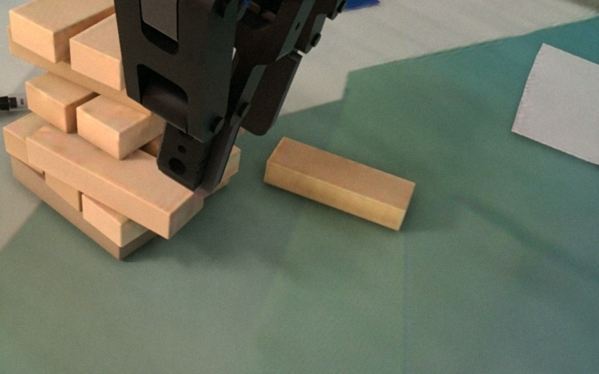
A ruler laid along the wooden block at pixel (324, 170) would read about 75 mm.
